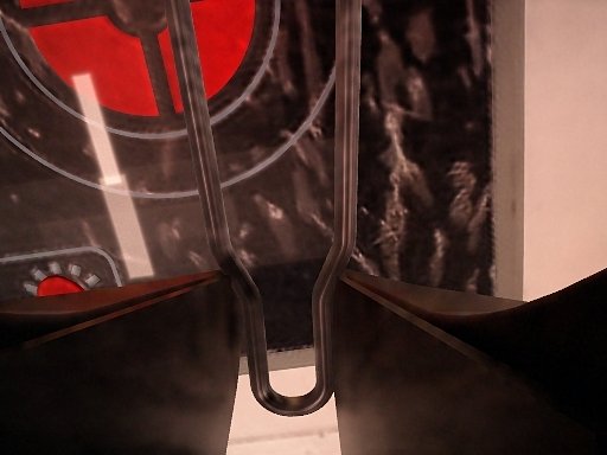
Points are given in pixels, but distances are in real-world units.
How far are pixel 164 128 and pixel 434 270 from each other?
78 millimetres

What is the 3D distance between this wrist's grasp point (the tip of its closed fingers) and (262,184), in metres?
0.05

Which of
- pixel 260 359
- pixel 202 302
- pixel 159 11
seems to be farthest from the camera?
pixel 159 11

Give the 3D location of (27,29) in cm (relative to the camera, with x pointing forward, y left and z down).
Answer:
(13.2, 6.0, -4.3)

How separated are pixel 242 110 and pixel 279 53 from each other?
1.6 centimetres

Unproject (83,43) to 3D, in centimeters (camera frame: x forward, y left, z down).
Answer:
(13.3, 4.8, -4.1)

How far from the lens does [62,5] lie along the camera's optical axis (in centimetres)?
13.0

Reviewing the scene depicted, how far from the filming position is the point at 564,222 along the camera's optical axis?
0.520 feet

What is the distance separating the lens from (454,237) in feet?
0.51

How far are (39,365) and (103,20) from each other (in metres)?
0.12

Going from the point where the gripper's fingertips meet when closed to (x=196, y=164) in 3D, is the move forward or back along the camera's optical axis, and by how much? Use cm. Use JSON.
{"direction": "back", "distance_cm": 2.2}

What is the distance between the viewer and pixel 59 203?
15.0 cm

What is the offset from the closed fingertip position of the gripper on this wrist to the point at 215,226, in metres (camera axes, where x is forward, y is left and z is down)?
(-0.018, 0.008, -0.011)

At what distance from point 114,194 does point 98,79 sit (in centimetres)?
2.8

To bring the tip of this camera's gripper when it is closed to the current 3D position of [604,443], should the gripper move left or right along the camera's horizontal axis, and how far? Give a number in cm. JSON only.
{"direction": "right", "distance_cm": 1.6}

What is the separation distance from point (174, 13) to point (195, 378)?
0.04 m

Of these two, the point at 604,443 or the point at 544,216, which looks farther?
the point at 544,216

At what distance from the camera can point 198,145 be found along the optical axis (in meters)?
0.08

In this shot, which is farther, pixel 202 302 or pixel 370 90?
pixel 370 90

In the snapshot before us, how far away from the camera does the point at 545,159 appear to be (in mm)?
151

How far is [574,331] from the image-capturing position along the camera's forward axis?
0.02m

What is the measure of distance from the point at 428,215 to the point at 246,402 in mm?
81

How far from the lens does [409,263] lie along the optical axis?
158 millimetres

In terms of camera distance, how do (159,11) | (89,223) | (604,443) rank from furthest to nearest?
(89,223) → (159,11) → (604,443)

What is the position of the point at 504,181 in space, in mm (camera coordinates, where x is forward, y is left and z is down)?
(149, -49, -11)

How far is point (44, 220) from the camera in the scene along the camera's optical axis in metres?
0.15

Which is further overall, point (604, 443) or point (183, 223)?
point (183, 223)
